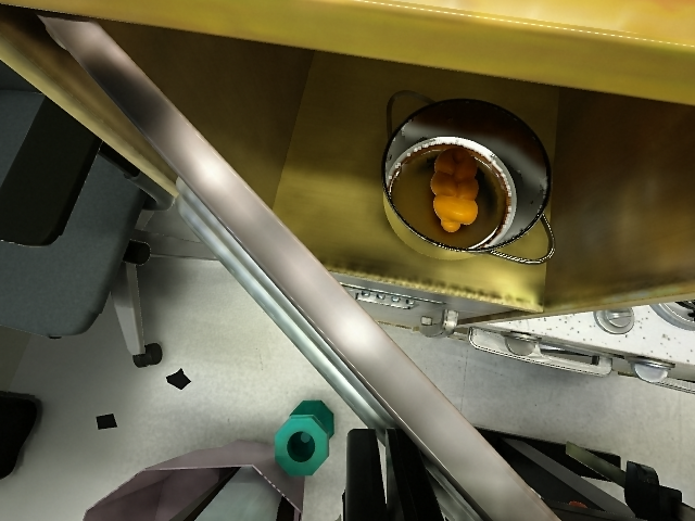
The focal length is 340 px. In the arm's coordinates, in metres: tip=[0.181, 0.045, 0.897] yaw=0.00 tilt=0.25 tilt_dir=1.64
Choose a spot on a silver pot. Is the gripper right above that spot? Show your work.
Silver pot: at (477, 131)
Where the gripper would land: (355, 348)
Error right in the picture ≈ 0.106 m
Error up in the picture ≈ 0.212 m
Picture right, in the arm's axes = (cos(yaw), sin(yaw)) = (cos(0.00), sin(0.00)) = (1.000, 0.000)
Picture up, in the arm's axes = (-sin(yaw), cos(yaw)) = (0.000, 1.000)
Move = error right · picture right + error up · picture up = 0.106 · (1.000, 0.000) + 0.212 · (0.000, 1.000) = (0.106, 0.212) m
New position = tip + move = (0.181, 0.045) + (0.106, 0.212) = (0.287, 0.257) m
Distance to move = √(0.106² + 0.212²) = 0.237 m
Lined up (within 0.02 m)? 0.237 ≥ 0.02, so no
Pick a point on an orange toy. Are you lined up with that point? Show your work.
Orange toy: at (463, 207)
Where the gripper would land: (355, 348)
Error right in the picture ≈ 0.089 m
Error up in the picture ≈ 0.141 m
Picture right, in the arm's axes = (cos(yaw), sin(yaw)) = (cos(0.00), sin(0.00)) = (1.000, 0.000)
Picture up, in the arm's axes = (-sin(yaw), cos(yaw)) = (0.000, 1.000)
Move = error right · picture right + error up · picture up = 0.089 · (1.000, 0.000) + 0.141 · (0.000, 1.000) = (0.089, 0.141) m
New position = tip + move = (0.181, 0.045) + (0.089, 0.141) = (0.270, 0.186) m
Distance to move = √(0.089² + 0.141²) = 0.167 m
Lined up (within 0.02 m)? 0.167 ≥ 0.02, so no
